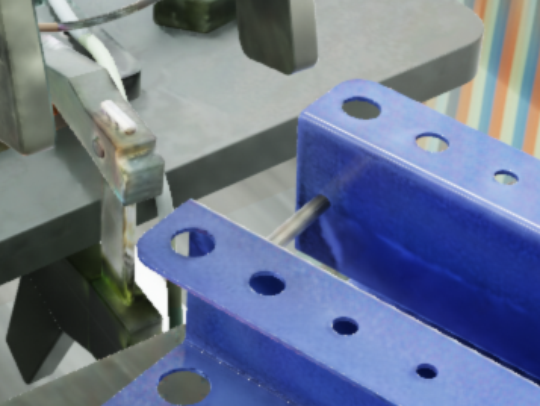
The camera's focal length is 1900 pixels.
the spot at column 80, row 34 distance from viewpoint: 75.1 cm
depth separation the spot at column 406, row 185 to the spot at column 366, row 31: 33.1 cm
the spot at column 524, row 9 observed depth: 161.4 cm
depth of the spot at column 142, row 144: 66.8 cm
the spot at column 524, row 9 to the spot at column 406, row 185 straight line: 117.0 cm
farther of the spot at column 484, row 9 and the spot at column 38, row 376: The spot at column 484, row 9
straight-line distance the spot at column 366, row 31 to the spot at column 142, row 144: 16.6 cm
